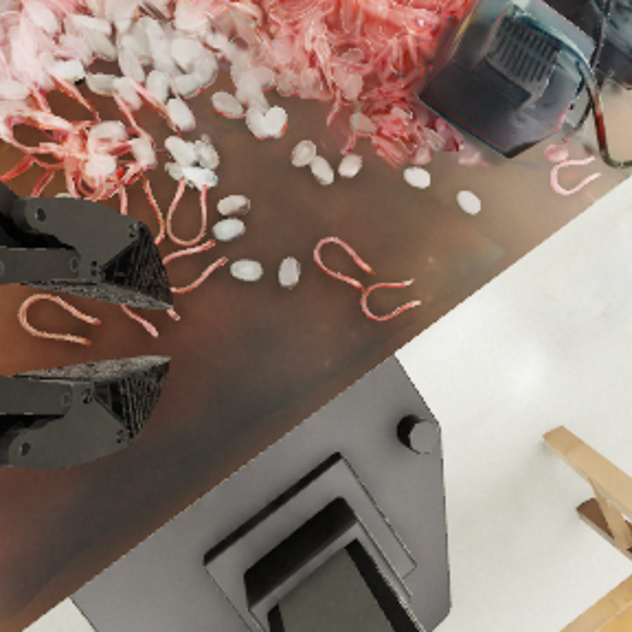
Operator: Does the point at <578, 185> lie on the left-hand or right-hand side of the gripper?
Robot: right
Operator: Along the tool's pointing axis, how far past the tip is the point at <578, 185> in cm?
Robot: 12.7 cm
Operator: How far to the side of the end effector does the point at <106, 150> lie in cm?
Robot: left by 4.5 cm
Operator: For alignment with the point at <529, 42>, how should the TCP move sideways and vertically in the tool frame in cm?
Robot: right by 18.4 cm and up by 15.8 cm
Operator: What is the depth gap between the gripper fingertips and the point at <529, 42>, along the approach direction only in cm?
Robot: 4.7 cm
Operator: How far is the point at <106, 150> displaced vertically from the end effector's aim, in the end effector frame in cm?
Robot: up by 9.9 cm
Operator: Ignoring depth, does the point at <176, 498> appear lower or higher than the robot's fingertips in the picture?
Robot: lower
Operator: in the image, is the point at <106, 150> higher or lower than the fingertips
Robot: higher
